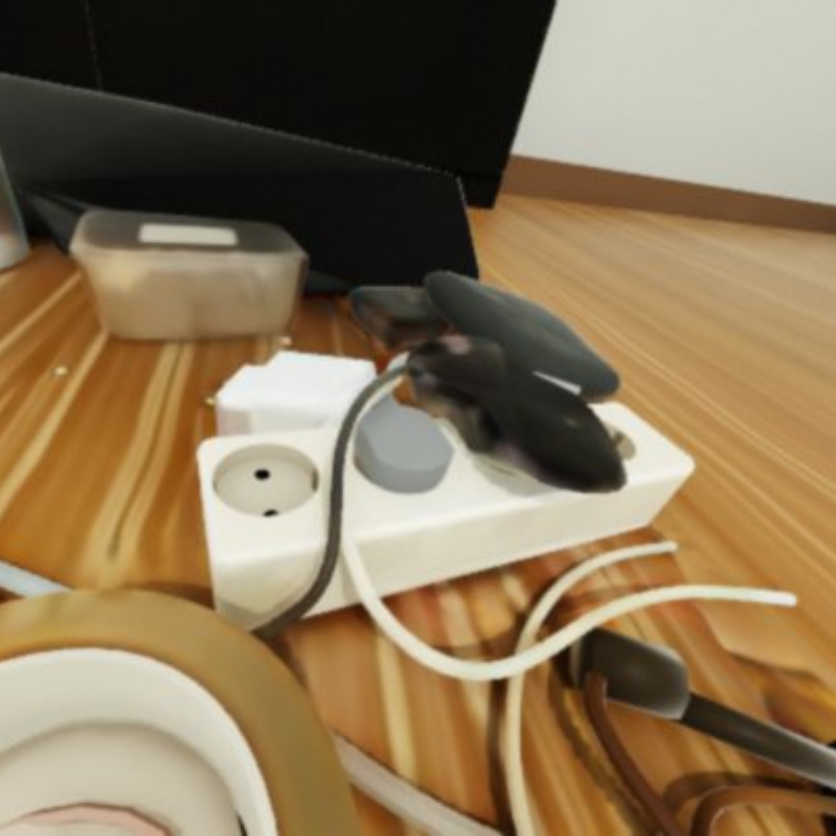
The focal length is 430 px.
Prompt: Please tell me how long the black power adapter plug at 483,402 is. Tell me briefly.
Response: 87 mm, roughly.

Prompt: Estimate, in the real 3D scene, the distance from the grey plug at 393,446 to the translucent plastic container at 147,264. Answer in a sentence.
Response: I'd say 190 mm.

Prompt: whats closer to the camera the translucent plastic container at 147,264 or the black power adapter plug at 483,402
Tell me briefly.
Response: Closer: the black power adapter plug

